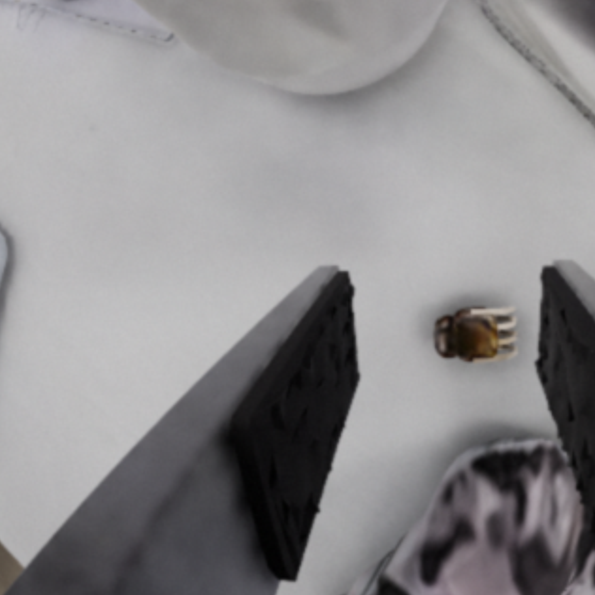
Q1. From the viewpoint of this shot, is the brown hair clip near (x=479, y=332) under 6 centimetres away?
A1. no

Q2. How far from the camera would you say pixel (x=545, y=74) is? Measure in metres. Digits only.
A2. 0.152

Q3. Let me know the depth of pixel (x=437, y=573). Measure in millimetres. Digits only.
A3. 125

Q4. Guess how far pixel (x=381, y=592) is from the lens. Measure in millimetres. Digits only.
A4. 135

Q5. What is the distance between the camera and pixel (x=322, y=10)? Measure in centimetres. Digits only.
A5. 9.8

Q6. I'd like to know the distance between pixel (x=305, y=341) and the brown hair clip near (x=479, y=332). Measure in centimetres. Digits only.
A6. 10.5

